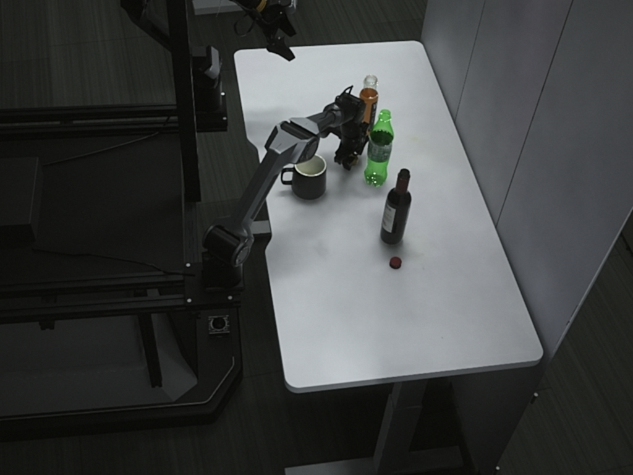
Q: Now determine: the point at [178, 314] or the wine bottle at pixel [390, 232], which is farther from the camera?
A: The more distant is the point at [178, 314].
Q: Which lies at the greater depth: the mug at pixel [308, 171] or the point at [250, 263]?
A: I think the point at [250, 263].
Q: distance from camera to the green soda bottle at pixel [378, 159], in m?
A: About 2.14 meters from the camera.
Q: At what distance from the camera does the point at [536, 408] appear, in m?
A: I'd say 2.66 meters.
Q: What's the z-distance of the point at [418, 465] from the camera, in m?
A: I'd say 2.49 meters.
